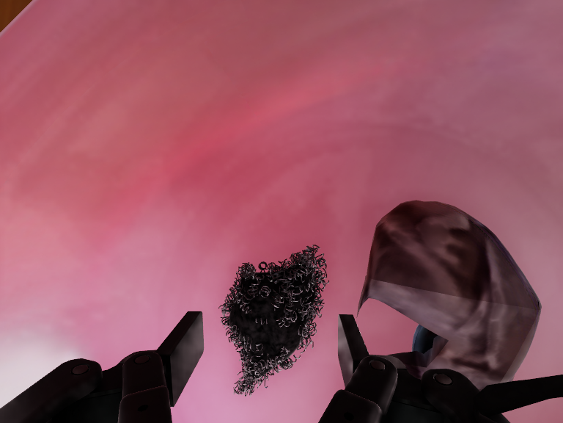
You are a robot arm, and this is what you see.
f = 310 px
> Is the point at (505, 188) or the point at (429, 334) nearer my end effector?
the point at (429, 334)
> To aim straight at the point at (517, 149), how far up or down in the gripper frame should the gripper travel?
8.7 cm up
> Along the approach direction, how far must the gripper still advance to reach the point at (517, 149)?
1.0 cm
> What left-right shift would put the TCP in line with the point at (517, 149)?
11.8 cm to the right
